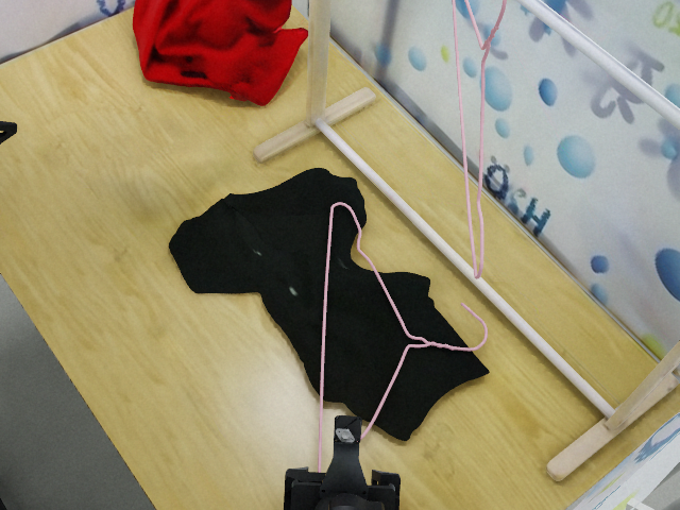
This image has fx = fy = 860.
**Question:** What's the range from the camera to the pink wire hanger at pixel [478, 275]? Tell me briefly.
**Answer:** About 86.6 cm.

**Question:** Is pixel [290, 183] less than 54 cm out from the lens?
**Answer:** No.

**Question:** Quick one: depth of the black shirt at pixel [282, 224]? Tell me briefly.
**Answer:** About 113.4 cm.

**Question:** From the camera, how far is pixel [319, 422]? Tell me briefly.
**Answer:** Estimated at 99.8 cm.

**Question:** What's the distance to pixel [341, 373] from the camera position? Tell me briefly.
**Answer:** Somewhere near 103.5 cm.

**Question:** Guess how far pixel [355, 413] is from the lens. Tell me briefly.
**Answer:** 101.0 cm.

